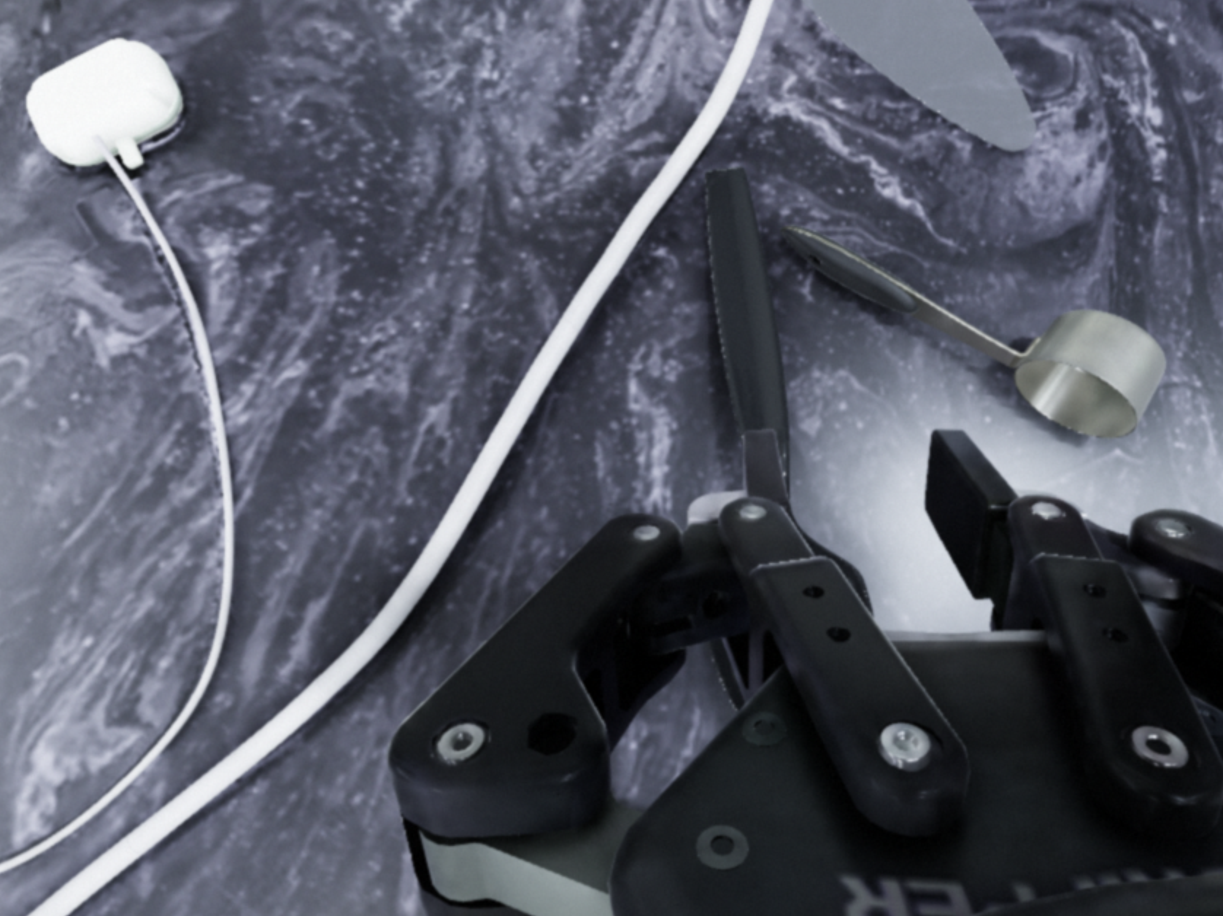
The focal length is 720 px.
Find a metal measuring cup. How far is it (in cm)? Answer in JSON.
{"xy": [1118, 372], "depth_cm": 23.2}
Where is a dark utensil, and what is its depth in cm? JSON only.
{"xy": [746, 361], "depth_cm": 26.4}
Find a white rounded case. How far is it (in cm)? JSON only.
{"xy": [101, 92], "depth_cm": 29.9}
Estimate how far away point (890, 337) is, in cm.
28.2
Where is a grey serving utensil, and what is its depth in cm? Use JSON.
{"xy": [923, 13], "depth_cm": 30.3}
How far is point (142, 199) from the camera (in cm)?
30.1
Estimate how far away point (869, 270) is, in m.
0.267
